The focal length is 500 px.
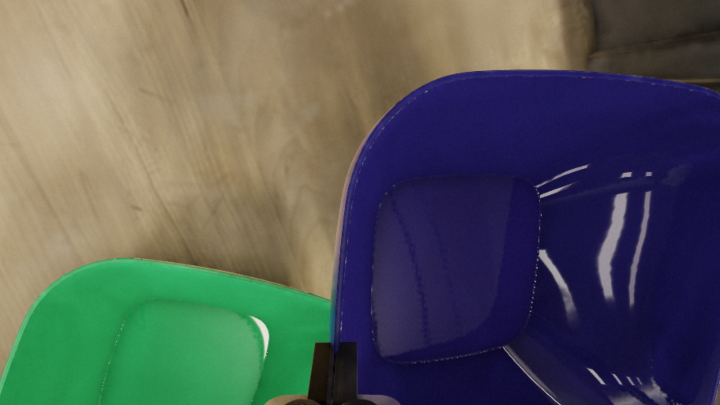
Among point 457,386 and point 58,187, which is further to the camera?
point 58,187

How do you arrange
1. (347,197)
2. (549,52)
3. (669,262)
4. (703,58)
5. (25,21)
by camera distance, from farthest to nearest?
(549,52)
(703,58)
(25,21)
(669,262)
(347,197)

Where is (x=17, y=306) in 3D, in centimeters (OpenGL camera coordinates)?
(-21.4, -6.5, -30.9)

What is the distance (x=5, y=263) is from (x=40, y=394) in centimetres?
8.3

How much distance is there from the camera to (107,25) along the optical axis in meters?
0.30

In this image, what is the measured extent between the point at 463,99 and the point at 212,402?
28.9 cm

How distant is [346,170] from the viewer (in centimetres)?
37.1

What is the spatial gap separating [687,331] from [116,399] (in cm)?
34.6

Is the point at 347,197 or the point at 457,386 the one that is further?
the point at 457,386

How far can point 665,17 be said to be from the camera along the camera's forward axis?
35.6 centimetres

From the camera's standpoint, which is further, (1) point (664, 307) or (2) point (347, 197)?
(1) point (664, 307)

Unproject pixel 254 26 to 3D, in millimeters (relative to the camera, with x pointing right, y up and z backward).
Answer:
(-70, 117, -331)

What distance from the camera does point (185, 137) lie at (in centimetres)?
32.7

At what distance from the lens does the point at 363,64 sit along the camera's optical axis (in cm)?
36.2

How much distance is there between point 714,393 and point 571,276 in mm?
82

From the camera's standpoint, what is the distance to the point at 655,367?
0.26 meters

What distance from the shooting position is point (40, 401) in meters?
0.28

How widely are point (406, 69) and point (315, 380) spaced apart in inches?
11.01

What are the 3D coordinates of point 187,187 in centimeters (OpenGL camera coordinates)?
(-11.5, 1.0, -33.3)

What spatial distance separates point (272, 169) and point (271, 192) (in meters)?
0.02

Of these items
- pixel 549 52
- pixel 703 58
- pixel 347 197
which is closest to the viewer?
pixel 347 197

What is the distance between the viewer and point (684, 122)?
0.23m

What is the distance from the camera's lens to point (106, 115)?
0.31m
